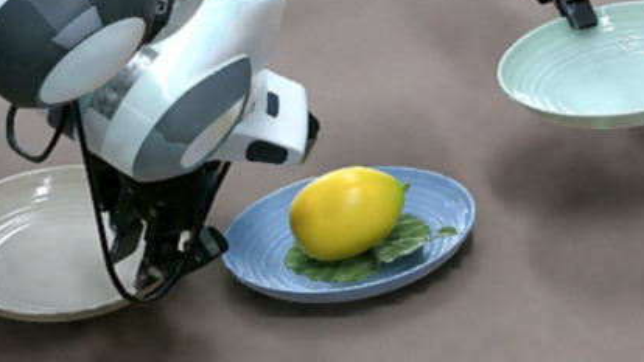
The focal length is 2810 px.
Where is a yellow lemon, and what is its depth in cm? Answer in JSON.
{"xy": [319, 229], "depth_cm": 213.3}
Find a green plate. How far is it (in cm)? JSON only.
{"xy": [559, 64], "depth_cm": 222.4}
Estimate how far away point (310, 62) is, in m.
2.533
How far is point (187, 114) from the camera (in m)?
1.846
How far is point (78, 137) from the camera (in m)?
1.823
